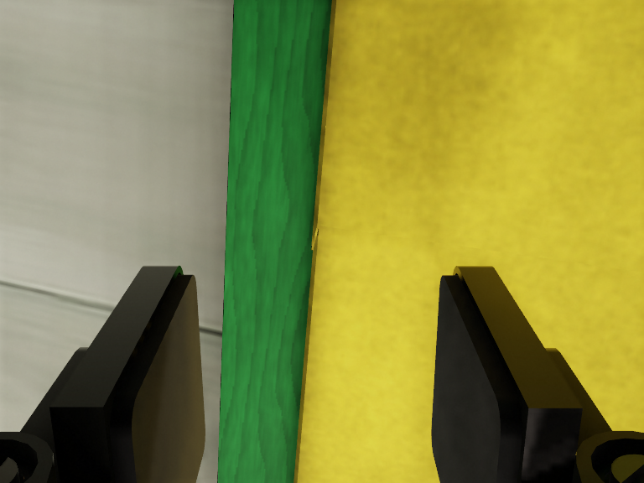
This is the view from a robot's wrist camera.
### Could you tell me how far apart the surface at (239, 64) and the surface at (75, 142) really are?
roughly 11 cm

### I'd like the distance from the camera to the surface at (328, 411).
roughly 15 cm

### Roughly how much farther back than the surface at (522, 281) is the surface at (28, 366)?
roughly 13 cm

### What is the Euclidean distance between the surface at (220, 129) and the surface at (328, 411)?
roughly 10 cm

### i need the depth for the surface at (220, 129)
roughly 22 cm

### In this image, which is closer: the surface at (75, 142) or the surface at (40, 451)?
the surface at (40, 451)

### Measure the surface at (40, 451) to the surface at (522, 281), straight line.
roughly 9 cm

